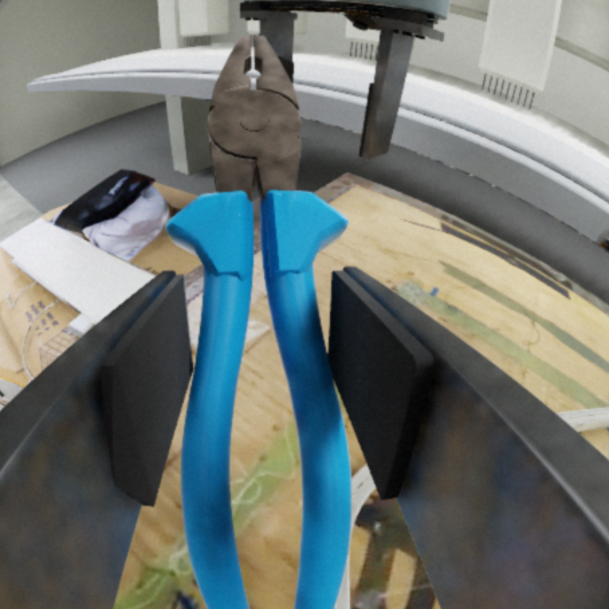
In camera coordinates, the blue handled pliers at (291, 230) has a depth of 92 mm.
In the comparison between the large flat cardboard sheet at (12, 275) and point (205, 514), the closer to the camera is point (205, 514).
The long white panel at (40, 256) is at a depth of 555 mm.
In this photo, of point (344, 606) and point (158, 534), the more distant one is point (158, 534).
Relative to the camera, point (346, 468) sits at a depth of 85 mm.
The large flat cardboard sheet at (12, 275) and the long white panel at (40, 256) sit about 86 mm from each other.
